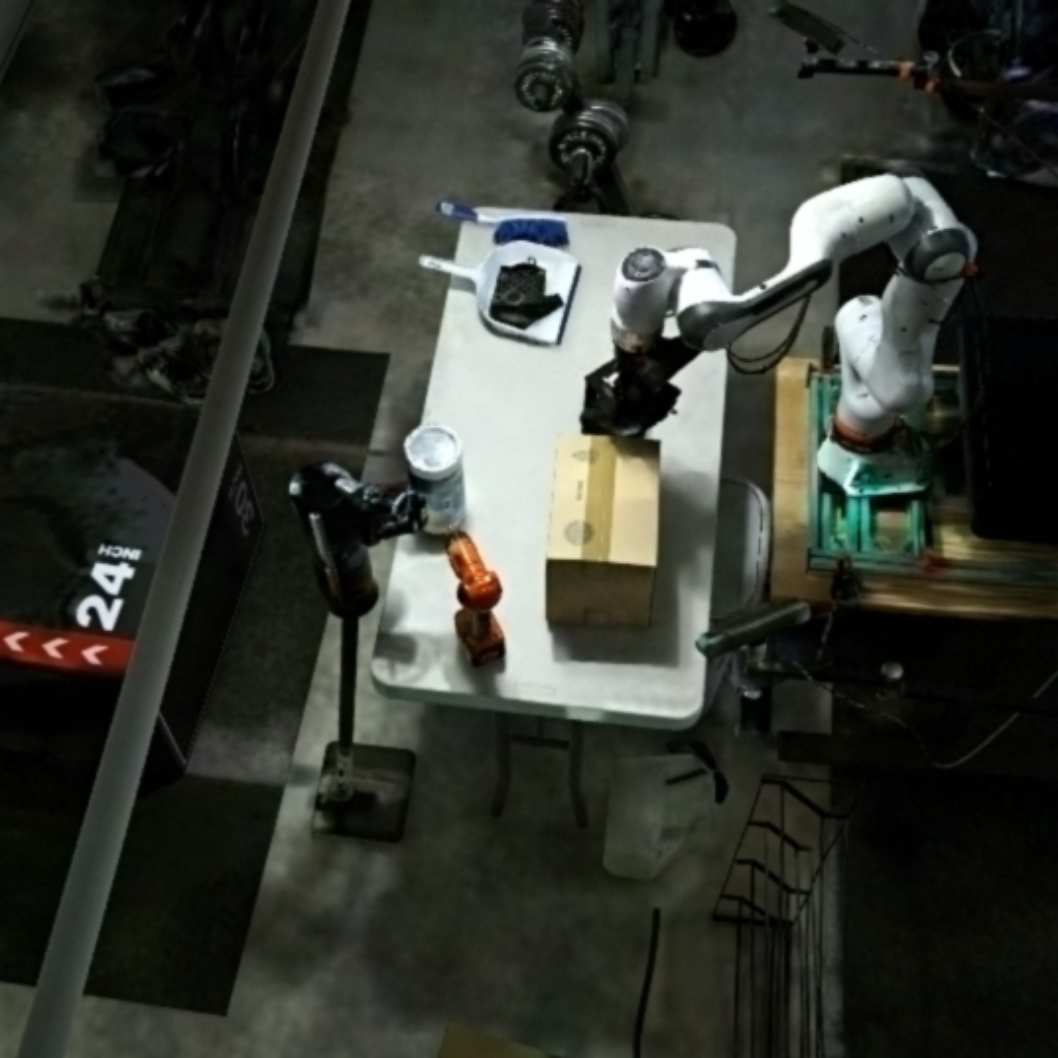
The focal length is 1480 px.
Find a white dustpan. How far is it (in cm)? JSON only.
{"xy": [566, 270], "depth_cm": 318.9}
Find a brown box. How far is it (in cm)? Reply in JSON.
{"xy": [597, 475], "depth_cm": 265.1}
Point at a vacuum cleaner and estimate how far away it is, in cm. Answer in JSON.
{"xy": [357, 779], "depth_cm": 348.3}
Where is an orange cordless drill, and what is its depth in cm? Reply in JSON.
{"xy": [475, 586], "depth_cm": 250.4}
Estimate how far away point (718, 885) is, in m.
3.336
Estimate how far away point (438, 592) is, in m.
2.798
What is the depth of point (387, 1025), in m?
3.223
